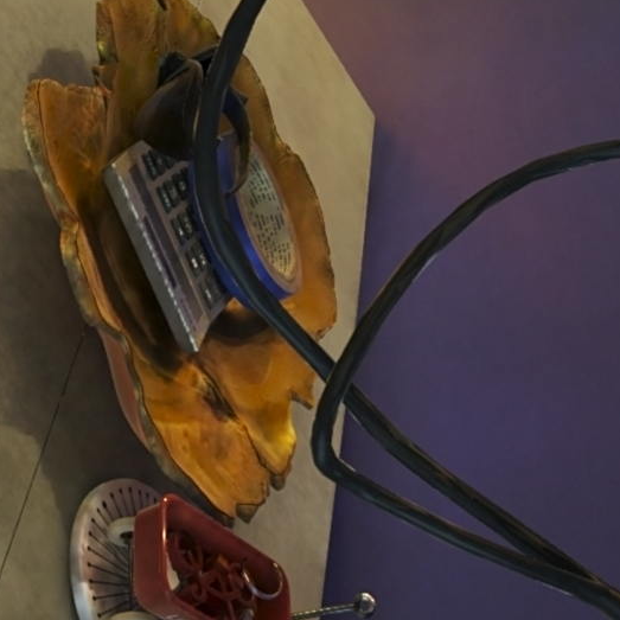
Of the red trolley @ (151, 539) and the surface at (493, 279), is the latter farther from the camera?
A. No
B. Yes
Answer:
B. Yes
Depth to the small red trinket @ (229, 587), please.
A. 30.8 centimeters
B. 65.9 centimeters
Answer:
B. 65.9 centimeters
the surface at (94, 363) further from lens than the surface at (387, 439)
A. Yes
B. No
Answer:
A. Yes
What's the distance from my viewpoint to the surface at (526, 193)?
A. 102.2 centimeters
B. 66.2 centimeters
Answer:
A. 102.2 centimeters
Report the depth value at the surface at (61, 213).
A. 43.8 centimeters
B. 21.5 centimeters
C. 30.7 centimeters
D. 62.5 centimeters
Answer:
D. 62.5 centimeters
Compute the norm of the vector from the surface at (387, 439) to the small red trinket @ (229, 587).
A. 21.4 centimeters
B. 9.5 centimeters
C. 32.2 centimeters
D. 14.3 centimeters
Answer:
C. 32.2 centimeters
